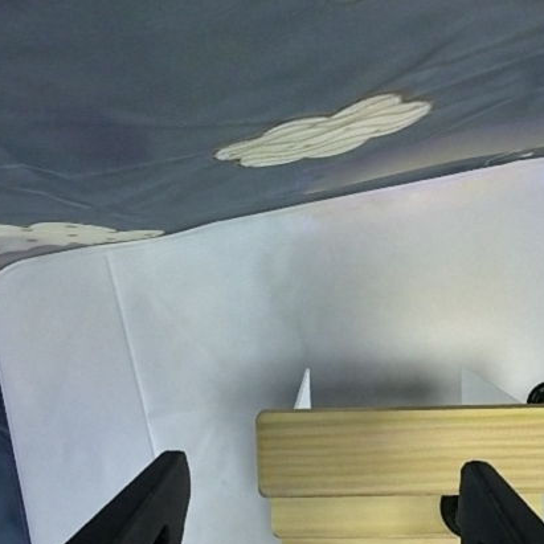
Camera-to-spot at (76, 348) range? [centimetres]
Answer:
44.0 cm
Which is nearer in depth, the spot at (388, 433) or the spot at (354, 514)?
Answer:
The spot at (388, 433)
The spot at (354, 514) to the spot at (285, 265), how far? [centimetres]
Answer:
22.4 cm
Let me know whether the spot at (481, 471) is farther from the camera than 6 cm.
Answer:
Yes
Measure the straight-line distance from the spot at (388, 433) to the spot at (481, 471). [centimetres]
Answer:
18.3 cm
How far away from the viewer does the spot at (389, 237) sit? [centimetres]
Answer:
39.5 cm
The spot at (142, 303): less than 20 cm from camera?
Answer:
No
